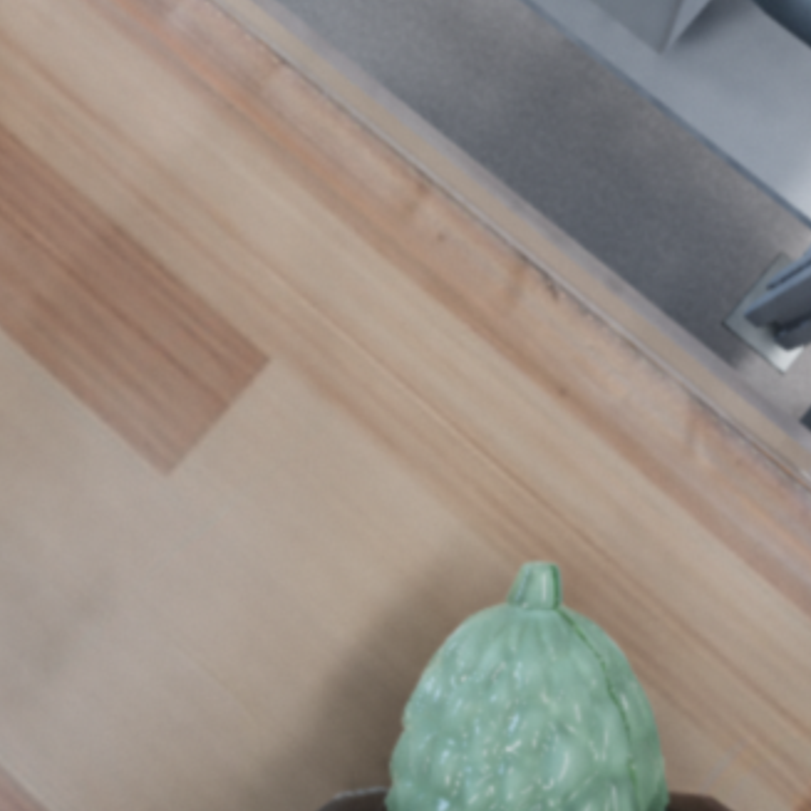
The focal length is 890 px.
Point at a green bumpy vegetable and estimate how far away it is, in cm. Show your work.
Pixel: (522, 678)
Opposite edges: (389, 766), (664, 773)
Span in pixels = √((664 − 389)² + (773 − 766)²) = 275 px
Actual span ≈ 3.8 cm
Depth = focal length × actual span / span in pixels = 890 × 3.8 / 275 = 12.3 cm
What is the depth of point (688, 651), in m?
0.170
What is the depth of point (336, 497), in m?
0.174
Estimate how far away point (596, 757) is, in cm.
11.8
